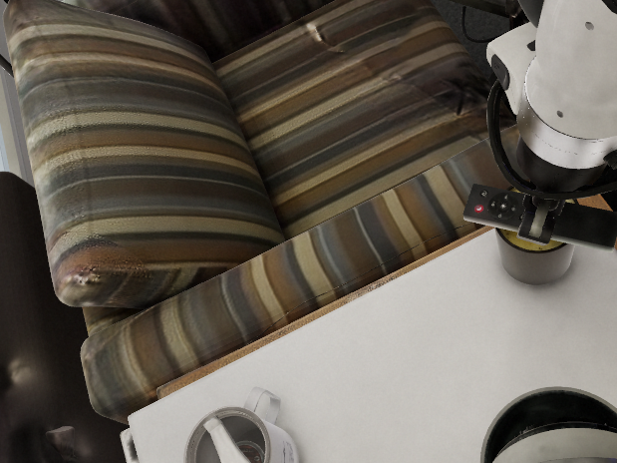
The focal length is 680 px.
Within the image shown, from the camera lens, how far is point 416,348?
2.567 ft

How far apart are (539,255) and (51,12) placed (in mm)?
901

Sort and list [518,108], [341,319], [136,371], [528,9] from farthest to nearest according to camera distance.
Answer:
[136,371] > [341,319] > [518,108] > [528,9]

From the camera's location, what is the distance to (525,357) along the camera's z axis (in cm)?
74.2

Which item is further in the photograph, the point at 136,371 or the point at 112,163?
the point at 112,163

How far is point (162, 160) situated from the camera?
104.3cm

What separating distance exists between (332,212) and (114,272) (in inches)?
15.96

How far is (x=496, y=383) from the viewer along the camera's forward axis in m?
0.739

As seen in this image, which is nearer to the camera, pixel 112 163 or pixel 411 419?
pixel 411 419

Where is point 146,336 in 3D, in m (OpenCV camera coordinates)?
(-0.219, 0.142, 0.943)

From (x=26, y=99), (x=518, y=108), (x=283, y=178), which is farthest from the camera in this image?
(x=283, y=178)

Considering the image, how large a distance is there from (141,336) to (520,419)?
0.602 meters

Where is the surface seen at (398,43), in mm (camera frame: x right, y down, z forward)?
(172, -358, 1296)

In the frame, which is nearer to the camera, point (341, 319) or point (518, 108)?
point (518, 108)

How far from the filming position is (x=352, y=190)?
3.866 ft

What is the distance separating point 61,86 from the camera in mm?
1057

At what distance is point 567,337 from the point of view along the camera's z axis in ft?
2.421

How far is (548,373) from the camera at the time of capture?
0.728 metres

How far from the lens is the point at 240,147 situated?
120.3 cm

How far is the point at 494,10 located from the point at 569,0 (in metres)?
0.572

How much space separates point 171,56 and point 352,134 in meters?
0.351

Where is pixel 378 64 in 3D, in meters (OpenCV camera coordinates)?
(0.132, -0.315, 1.284)

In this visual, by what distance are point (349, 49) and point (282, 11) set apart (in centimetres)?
18.8
